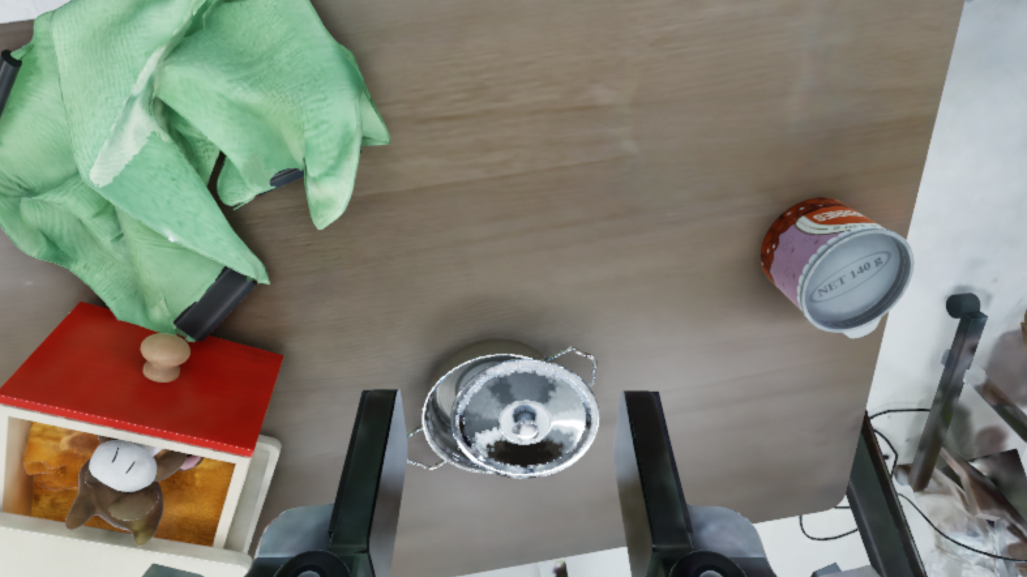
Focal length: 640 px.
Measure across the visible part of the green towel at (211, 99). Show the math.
Real size ≈ 18.8 cm
Edge pixels: (31, 255), (315, 10)
Apparent size = √((315 - 31)² + (255 - 10)²) = 375 px
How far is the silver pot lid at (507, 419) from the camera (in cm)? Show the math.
Real size ≈ 9.7 cm
Edge pixels: (450, 419), (598, 419)
Apparent size = 598 - 450 = 148 px
Depth = focal length × real size / apparent size = 640 × 9.7 / 148 = 41.9 cm
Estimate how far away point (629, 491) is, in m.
0.123
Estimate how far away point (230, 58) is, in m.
0.301
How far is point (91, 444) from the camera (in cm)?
33.7
